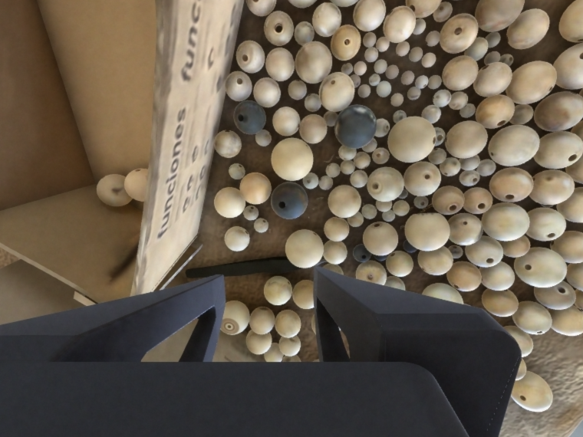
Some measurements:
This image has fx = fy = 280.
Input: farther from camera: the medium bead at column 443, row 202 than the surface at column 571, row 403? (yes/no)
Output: no
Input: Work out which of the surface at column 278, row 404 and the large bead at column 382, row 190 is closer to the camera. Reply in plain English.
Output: The surface at column 278, row 404 is the nearer one.
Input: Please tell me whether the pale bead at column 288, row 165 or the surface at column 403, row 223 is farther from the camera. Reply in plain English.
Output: The farther one is the surface at column 403, row 223.
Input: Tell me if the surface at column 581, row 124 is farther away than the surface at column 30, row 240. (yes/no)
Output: yes
